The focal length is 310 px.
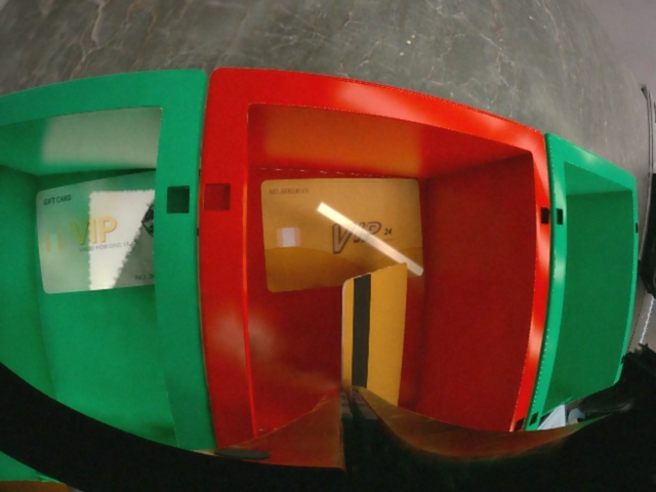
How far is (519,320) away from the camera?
104 millimetres

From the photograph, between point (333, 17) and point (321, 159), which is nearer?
point (321, 159)

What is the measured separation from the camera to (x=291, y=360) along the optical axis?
15.2 centimetres

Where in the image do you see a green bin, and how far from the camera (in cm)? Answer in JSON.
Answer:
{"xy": [611, 259], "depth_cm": 14.6}

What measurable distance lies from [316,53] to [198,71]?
0.112m

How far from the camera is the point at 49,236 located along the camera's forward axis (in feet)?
0.377

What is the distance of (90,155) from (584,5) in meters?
0.609

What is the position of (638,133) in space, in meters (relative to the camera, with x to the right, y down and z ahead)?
(0.471, -0.170, 0.282)

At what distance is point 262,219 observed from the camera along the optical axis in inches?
5.72

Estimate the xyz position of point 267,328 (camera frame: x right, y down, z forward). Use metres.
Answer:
(-0.030, 0.041, 0.148)

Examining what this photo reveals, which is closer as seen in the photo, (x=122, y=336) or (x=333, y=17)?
(x=122, y=336)

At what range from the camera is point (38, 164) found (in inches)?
3.71

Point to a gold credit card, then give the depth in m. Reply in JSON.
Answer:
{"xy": [352, 227], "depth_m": 0.157}

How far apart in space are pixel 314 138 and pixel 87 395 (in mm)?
176

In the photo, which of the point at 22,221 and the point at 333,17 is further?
the point at 333,17

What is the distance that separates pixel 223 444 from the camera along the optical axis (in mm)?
70

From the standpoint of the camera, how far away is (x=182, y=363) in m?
0.067

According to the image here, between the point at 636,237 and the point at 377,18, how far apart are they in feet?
0.722

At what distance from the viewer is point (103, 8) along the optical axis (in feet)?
0.381
